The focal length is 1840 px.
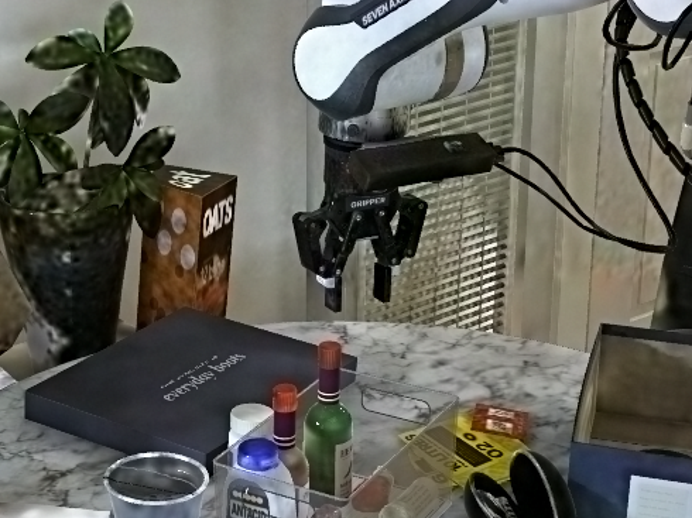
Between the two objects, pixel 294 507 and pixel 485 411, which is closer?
pixel 294 507

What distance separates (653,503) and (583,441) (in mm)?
185

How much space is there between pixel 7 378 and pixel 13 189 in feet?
0.81

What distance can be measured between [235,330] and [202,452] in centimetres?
32.2

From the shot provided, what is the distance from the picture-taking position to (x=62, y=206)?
2345 mm

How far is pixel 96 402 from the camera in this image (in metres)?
2.07

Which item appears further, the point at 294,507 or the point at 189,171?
the point at 189,171

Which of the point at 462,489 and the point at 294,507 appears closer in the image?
the point at 294,507

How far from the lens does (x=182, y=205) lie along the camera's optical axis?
2.38 m

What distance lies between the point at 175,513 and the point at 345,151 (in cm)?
37.3

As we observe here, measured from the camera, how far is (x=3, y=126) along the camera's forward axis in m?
2.34

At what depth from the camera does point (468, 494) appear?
1865 mm

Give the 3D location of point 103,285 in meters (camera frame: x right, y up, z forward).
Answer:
(-0.318, -0.035, 2.400)

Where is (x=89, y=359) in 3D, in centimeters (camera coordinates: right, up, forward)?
(-30.5, -11.9, 217.3)

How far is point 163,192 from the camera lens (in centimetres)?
239.3

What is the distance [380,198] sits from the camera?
1780 millimetres

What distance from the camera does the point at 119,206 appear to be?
2.37 metres
